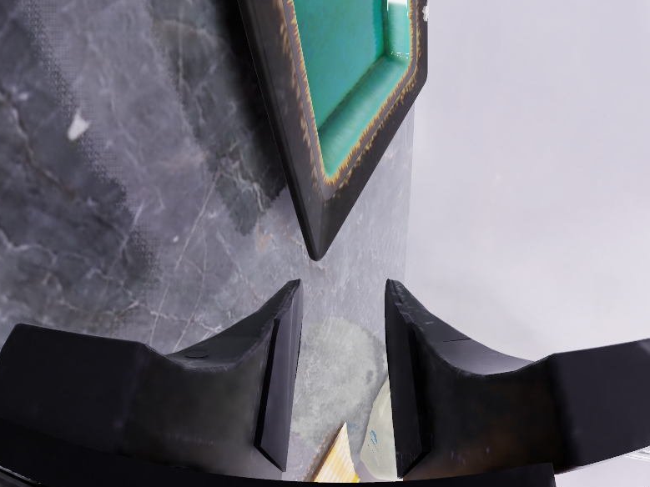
The square plate located at <326, 57>: still ahead of the fingertips after they advance 17 centimeters in the direction they face? True or false?
False.
so is the square plate located at <326, 57> left of the tool tip or what
True or false?
True.
I need the approach-axis distance from the fingertips to pixel <177, 120>. Give it in cm.
3.5 centimeters.
would 31 centimeters of forward travel leave the gripper short of pixel <364, 107>
True or false?
False.
For alignment with pixel <177, 120>, would you move the gripper left or right?
Left.
